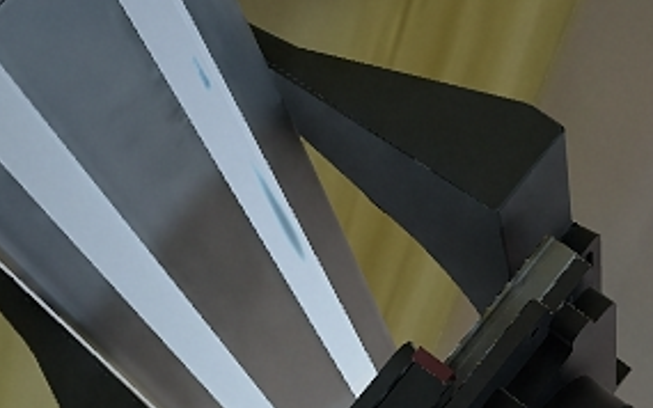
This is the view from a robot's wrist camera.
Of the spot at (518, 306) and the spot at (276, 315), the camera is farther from the spot at (276, 315).
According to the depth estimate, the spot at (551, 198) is 33.2 centimetres from the camera.
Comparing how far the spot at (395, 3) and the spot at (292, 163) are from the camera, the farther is the spot at (395, 3).
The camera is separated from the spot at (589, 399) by 32.7 centimetres.
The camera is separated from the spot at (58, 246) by 29.7 centimetres.
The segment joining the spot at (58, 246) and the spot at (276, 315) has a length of 11.4 centimetres.
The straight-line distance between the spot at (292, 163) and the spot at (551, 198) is 5.7 centimetres.
